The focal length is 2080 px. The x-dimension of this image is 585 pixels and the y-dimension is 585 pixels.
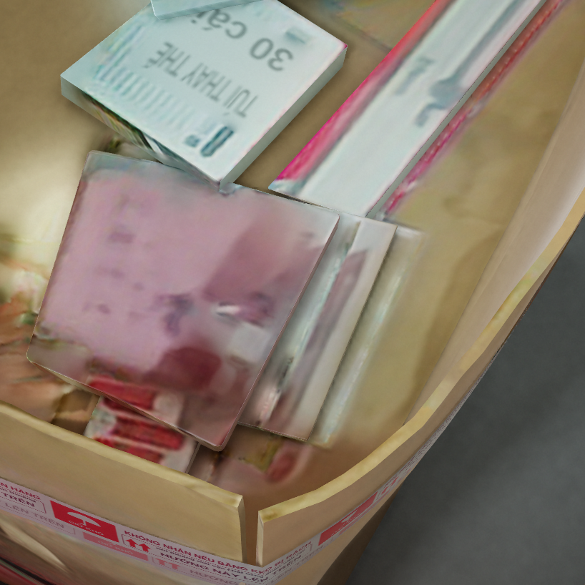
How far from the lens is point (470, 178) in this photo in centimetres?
166.7

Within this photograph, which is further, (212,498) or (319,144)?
(319,144)

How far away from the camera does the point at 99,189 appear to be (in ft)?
5.36

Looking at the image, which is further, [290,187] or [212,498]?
[290,187]

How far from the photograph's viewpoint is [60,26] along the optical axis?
1.70 metres

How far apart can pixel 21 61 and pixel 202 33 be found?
0.498 feet

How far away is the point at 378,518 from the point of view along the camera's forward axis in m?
2.15

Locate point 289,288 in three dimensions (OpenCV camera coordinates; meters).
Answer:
(-0.002, -0.003, 1.600)

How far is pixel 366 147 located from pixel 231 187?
0.12m

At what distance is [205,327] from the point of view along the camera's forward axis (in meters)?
1.59

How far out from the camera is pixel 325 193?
64.81 inches

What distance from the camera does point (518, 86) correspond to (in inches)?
66.76

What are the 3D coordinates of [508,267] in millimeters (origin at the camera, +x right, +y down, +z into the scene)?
(160, -19, 1535)

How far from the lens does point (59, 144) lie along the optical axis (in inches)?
65.53

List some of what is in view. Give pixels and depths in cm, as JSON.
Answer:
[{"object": "white box", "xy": [209, 90], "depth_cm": 164.0}, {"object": "flat pink packet", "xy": [198, 339], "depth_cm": 158.2}]

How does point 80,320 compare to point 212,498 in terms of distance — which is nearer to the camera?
point 212,498

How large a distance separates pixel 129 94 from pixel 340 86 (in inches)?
6.99

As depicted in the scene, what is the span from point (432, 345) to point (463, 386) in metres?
0.37
